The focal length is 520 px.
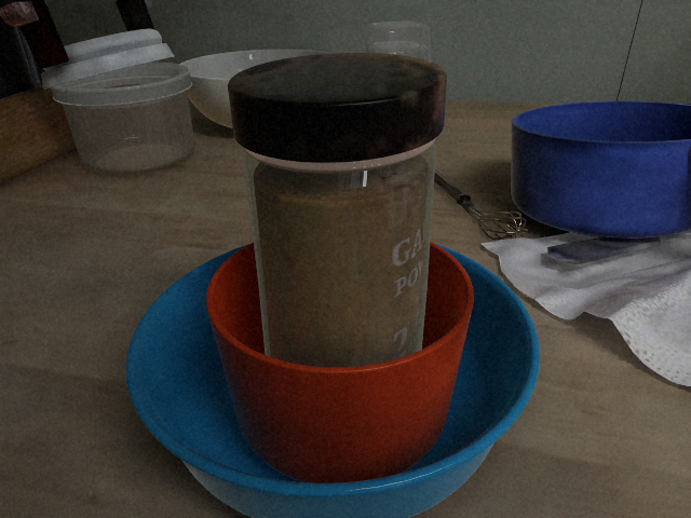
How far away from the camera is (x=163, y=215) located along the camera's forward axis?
0.316 meters

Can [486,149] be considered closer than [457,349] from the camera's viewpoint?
No

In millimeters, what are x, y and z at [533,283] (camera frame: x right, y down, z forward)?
(86, 11, 238)

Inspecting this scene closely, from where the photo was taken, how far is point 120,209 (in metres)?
0.324

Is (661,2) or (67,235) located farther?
(661,2)

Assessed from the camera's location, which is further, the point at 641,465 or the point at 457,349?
the point at 641,465

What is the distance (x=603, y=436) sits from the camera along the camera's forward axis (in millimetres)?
167

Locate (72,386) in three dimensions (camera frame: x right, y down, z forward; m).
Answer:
(-0.100, 0.047, 0.191)

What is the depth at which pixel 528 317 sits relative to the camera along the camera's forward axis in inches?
6.02

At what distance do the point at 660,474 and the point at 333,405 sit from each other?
106 millimetres

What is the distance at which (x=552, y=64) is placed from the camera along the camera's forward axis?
50.9cm

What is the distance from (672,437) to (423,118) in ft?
0.442

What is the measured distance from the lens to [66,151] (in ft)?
1.382

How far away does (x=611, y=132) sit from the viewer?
324mm

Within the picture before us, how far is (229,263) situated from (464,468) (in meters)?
0.086

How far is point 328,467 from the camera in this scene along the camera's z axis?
135 mm

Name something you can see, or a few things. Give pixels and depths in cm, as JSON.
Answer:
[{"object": "small metal whisk", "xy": [447, 188], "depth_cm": 33.3}, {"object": "dark utensil", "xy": [584, 255], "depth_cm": 24.4}, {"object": "deep blue bowl", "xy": [595, 172], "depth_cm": 24.2}, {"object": "white lid", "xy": [129, 54], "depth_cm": 34.2}]

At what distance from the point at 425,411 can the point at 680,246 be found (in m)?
0.205
